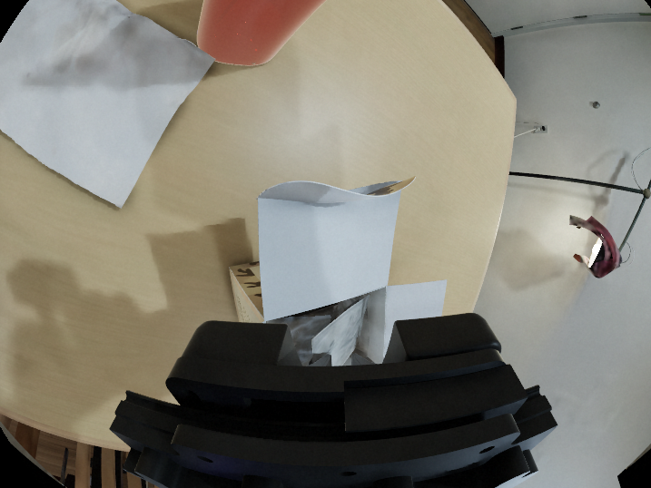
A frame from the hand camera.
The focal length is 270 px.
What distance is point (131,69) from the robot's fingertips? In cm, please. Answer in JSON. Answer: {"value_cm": 26.1}
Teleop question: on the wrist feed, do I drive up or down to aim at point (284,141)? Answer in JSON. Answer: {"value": "up"}
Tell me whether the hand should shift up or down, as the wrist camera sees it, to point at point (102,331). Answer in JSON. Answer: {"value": "down"}
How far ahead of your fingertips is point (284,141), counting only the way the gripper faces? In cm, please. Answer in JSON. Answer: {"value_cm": 12.9}
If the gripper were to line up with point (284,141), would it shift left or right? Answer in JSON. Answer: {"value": "left"}
